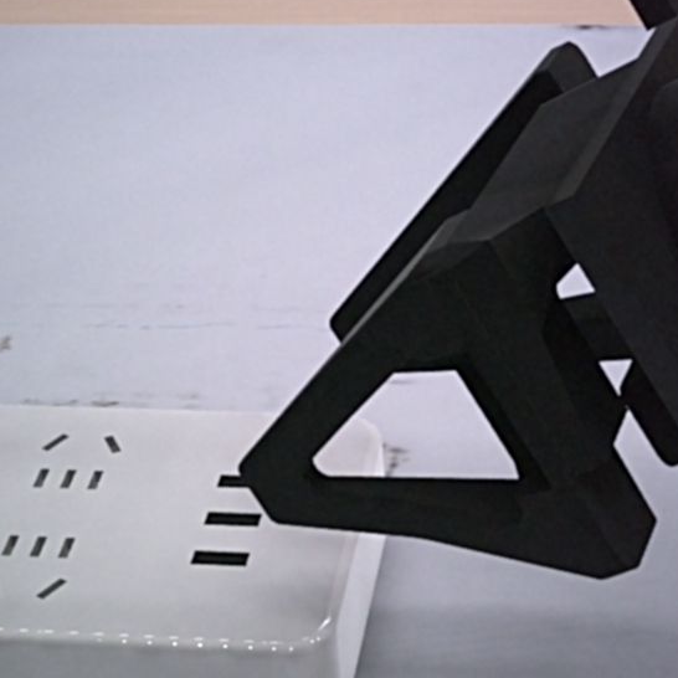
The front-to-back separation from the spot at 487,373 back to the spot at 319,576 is 9cm.
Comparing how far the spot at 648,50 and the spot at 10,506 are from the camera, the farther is the spot at 10,506.
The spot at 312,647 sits 44cm from the camera.
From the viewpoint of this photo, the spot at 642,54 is 40cm away.
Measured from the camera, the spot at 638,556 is 38cm away.
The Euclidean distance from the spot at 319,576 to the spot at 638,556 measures 9cm.
